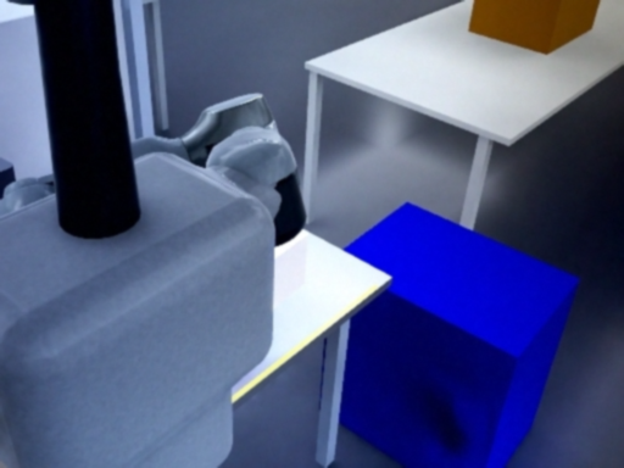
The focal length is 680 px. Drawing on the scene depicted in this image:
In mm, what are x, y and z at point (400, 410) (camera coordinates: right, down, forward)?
(253, 505, 1960)

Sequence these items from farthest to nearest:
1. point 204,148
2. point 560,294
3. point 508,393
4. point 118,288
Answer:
point 560,294
point 508,393
point 204,148
point 118,288

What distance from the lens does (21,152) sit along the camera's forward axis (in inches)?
67.91

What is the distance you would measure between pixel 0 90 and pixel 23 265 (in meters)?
1.211

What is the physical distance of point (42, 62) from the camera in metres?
0.559

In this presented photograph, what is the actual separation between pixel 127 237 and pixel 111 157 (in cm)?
7.2

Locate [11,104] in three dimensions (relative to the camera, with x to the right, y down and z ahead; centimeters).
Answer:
(-72.5, -31.3, 165.0)

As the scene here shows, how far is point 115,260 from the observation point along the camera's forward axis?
1.908 ft

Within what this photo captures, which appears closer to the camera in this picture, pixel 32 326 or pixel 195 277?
pixel 32 326

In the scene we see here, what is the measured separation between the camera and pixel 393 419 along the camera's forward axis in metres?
1.999

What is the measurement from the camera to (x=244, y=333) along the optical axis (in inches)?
27.93

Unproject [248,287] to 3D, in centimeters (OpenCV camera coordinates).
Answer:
(-6.4, 5.3, 67.9)

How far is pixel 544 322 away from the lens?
1718 millimetres

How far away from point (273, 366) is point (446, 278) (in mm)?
676

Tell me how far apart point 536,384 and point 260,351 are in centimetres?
144.2

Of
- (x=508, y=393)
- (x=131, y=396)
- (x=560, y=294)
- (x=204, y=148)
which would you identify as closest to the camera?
(x=131, y=396)

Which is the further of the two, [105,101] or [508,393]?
[508,393]

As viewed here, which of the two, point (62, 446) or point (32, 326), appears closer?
point (32, 326)

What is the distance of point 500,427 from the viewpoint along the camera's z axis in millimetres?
1771

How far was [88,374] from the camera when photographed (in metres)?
0.552

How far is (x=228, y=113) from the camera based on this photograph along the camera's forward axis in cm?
107.6

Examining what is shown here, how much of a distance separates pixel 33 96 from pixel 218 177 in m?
1.164

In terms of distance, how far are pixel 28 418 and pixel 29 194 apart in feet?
1.757
